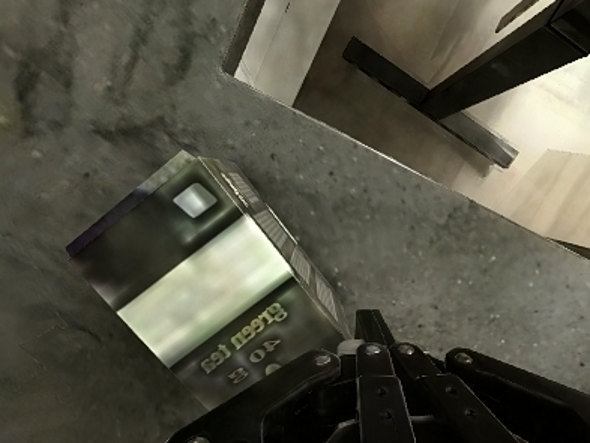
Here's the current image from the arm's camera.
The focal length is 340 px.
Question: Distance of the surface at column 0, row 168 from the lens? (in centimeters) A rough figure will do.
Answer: 26 centimeters.

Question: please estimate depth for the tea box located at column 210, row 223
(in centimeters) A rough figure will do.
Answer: 17 centimeters.

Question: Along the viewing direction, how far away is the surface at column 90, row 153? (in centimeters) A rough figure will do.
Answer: 26 centimeters.

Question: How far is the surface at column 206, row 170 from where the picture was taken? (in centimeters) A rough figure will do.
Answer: 17 centimeters.

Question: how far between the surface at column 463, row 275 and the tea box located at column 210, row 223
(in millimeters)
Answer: 200 millimeters.

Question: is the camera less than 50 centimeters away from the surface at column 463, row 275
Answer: Yes.

